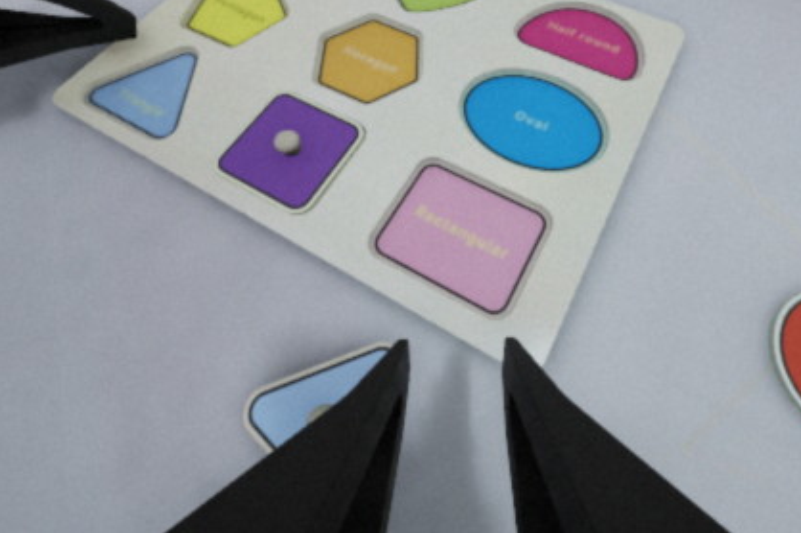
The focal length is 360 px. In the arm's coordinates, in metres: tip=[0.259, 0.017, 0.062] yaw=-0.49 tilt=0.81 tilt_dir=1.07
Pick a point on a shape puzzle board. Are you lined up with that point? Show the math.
Shape puzzle board: at (445, 215)
Going straight down, the gripper lands at: (455, 359)
Offset right in the picture: about -0.007 m
Offset up in the picture: about 0.068 m
Picture right, in the arm's axes = (cos(yaw), sin(yaw)) = (cos(-0.49), sin(-0.49)) = (0.882, -0.471)
Picture up, in the arm's axes = (-sin(yaw), cos(yaw)) = (0.471, 0.882)
Move = offset right * picture right + offset up * picture up = -0.007 * (0.882, -0.471) + 0.068 * (0.471, 0.882) = (0.026, 0.063) m
Goal = tip + move = (0.259, 0.017) + (0.026, 0.063) = (0.285, 0.080) m
Distance to move = sqrt(0.026^2 + 0.063^2) = 0.068 m
Lined up (within 0.02 m)? 0.068 >= 0.02, so no
